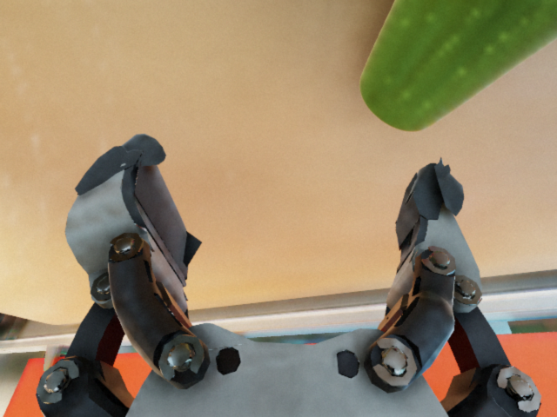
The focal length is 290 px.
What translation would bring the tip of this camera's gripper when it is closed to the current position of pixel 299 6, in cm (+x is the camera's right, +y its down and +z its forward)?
(0.7, -9.8, 4.1)

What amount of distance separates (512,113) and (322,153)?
0.147m

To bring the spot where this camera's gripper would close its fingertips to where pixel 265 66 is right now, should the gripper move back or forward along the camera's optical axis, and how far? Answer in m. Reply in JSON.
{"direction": "forward", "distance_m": 0.072}

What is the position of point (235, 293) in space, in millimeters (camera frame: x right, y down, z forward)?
(-87, 171, 592)

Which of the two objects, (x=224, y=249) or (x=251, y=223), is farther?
(x=224, y=249)

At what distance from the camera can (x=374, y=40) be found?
0.185 metres

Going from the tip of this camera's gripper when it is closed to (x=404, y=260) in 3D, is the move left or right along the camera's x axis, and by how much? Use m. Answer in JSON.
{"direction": "right", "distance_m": 0.038}

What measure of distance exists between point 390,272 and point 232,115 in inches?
14.79

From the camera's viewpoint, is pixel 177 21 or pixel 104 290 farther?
pixel 177 21

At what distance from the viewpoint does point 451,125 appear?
0.236 meters

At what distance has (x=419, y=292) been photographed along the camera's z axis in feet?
0.240

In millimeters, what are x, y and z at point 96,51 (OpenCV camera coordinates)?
(-122, -105, 196)

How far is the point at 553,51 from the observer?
187 mm

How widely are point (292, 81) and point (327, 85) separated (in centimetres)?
2.5

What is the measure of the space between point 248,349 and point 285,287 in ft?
1.649

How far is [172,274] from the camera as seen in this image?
103 mm

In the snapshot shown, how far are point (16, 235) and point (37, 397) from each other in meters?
0.474

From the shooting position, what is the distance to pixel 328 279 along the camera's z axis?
20.28 inches

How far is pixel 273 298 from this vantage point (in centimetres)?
61.2

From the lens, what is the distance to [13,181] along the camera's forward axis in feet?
1.032

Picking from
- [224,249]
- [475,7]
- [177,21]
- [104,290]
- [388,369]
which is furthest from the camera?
[224,249]

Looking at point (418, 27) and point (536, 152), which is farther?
point (536, 152)

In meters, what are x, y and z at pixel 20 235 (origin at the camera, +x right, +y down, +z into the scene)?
(-0.366, 0.039, 0.418)

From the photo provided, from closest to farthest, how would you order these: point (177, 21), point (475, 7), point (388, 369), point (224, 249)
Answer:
point (388, 369) < point (475, 7) < point (177, 21) < point (224, 249)

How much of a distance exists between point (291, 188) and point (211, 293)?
0.379 m

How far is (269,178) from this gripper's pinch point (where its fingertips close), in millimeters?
169

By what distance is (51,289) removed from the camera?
612 millimetres
